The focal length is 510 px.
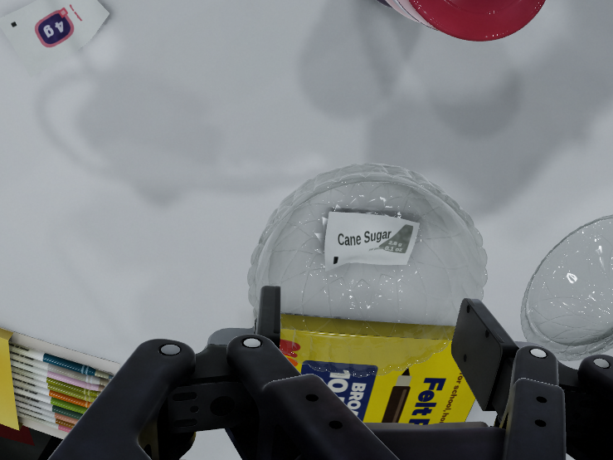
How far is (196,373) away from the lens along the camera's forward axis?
4.51 inches

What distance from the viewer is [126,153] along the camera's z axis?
281 mm

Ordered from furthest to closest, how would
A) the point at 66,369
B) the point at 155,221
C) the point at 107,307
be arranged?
the point at 66,369, the point at 107,307, the point at 155,221

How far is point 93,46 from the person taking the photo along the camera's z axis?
250 millimetres

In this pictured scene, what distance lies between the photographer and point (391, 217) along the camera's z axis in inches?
11.52

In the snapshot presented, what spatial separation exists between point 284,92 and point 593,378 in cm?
20.6

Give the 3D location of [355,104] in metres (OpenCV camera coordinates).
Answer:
(0.027, -0.067, 0.269)

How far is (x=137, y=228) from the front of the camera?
1.000 ft

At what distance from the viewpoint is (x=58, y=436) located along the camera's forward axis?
1.340 feet

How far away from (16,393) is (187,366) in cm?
36.7

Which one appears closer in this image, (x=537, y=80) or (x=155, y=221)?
(x=537, y=80)

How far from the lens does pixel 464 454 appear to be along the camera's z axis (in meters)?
0.089

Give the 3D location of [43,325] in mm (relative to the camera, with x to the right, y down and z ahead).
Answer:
(-197, 73, 345)

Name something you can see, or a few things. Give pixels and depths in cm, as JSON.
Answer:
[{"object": "white packet", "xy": [389, 242], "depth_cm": 29.6}]

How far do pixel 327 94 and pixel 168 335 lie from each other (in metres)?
0.198

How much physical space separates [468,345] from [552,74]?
0.182 m

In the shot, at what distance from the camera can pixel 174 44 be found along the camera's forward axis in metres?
0.252

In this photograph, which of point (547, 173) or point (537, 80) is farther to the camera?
point (547, 173)
